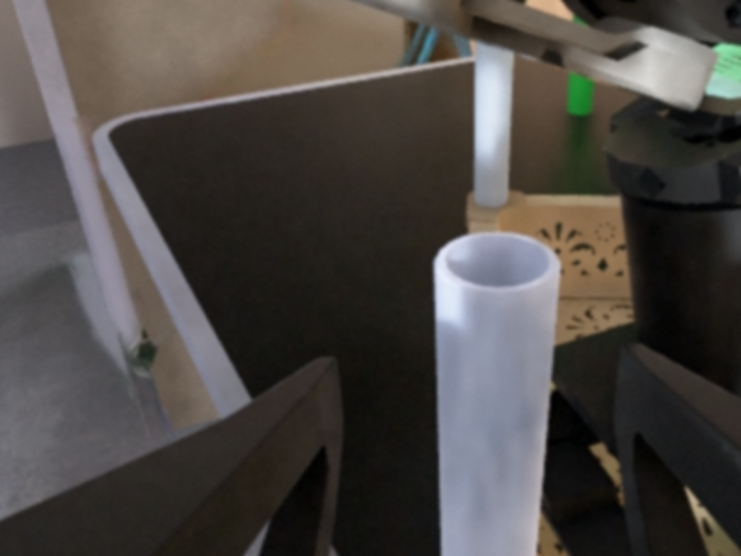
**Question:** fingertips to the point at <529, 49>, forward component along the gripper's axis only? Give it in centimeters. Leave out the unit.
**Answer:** 9.3

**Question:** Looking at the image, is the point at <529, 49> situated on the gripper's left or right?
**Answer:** right

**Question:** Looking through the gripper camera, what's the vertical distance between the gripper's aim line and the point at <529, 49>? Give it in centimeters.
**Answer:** up by 3.0

